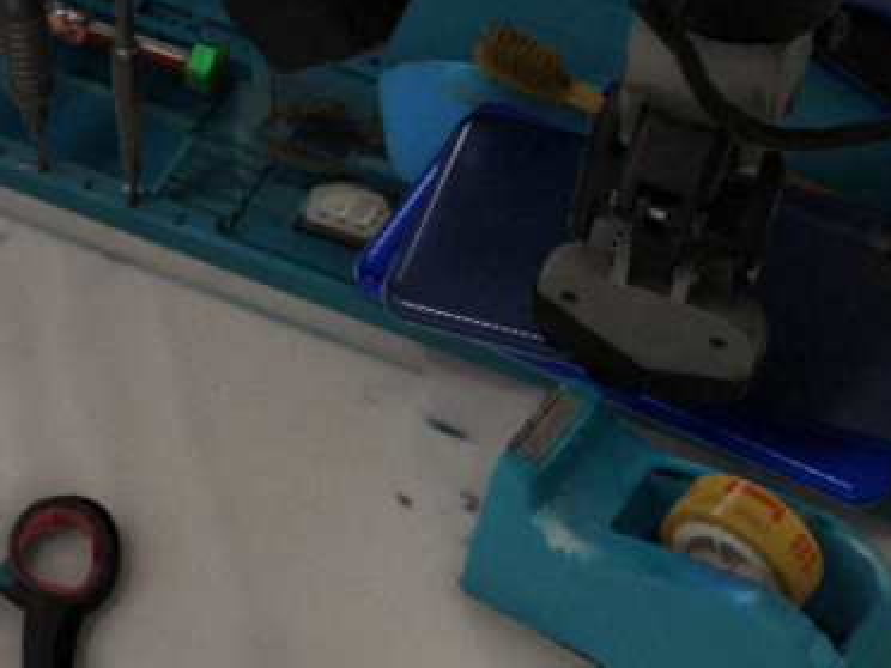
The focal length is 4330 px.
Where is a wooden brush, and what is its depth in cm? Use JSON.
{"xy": [559, 84], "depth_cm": 124.0}
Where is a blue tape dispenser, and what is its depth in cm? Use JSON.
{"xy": [592, 530], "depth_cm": 111.9}
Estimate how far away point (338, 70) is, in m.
1.267
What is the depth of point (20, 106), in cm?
126.0
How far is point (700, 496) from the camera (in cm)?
109.8
